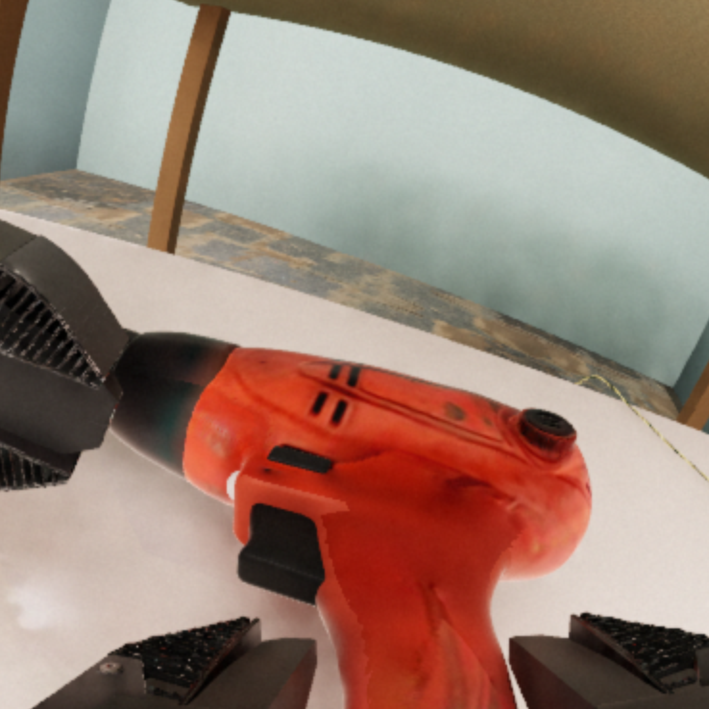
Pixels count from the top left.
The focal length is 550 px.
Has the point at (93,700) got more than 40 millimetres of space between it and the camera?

yes

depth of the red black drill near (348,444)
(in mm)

The red black drill near (348,444) sits about 171 millimetres away.

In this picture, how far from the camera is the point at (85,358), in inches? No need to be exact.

5 inches or so.

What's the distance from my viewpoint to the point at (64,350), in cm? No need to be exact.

13 centimetres.

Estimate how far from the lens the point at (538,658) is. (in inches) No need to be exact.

About 4 inches from the camera.

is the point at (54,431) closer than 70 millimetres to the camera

no

